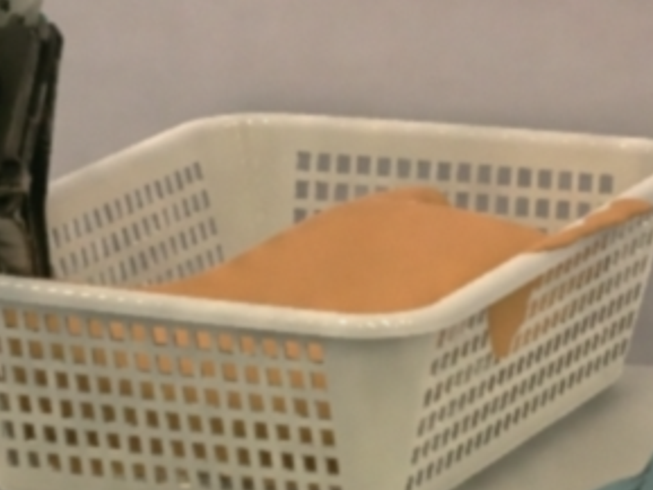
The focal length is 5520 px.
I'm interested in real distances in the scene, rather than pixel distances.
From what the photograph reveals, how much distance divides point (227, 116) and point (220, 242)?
64 mm

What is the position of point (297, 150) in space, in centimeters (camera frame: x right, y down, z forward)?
(-1.4, -4.5, 264.2)

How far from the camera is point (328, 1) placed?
2660 millimetres

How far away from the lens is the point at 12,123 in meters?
2.400

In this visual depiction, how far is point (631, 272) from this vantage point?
2522mm

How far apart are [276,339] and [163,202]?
301 mm

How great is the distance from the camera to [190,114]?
106.42 inches

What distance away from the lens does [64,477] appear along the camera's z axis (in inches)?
93.94

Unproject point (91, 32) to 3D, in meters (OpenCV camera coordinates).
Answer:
(-0.116, -0.104, 2.714)

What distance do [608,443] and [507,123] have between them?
22.8 centimetres

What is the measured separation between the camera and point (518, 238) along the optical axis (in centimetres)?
246.9

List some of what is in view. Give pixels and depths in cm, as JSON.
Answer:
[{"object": "white laundry basket", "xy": [229, 170], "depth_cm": 264.4}]

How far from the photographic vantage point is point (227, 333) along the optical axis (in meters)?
2.311

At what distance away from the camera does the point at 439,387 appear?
2336 millimetres

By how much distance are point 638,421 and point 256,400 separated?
0.725 ft
